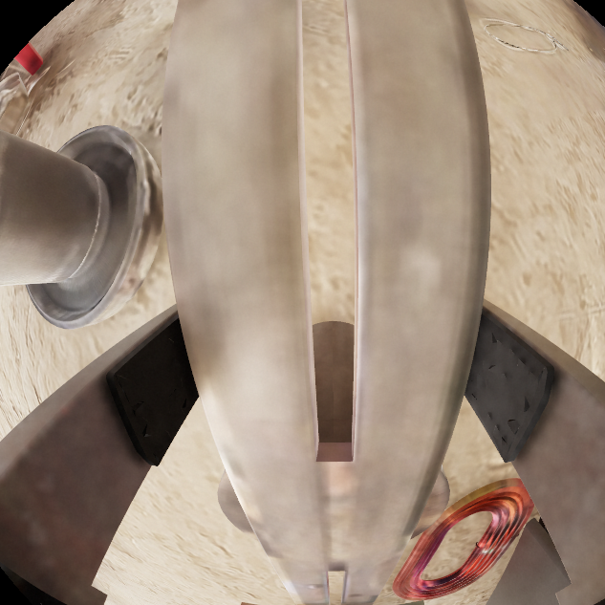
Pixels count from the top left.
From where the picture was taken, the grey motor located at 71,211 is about 6.4 inches away.
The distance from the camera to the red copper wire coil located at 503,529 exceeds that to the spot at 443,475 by 6.2 inches.
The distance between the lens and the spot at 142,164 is 7.9 inches.
